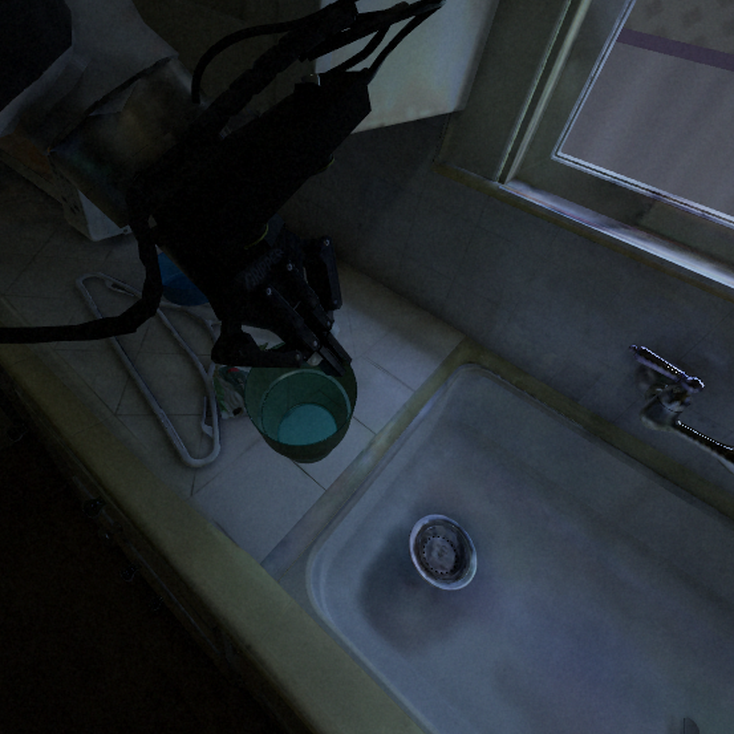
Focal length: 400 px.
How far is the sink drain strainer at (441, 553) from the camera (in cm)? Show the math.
Actual span ≈ 7.6 cm
Endpoints: (426, 569), (459, 536)
Apparent span = √((459 - 426)² + (569 - 536)²) = 47 px
Distance = focal length · actual span / apparent span = 400 · 7.6 / 47 = 64.7 cm
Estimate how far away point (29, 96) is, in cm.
15.8
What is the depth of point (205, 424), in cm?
51.5
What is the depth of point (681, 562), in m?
0.618
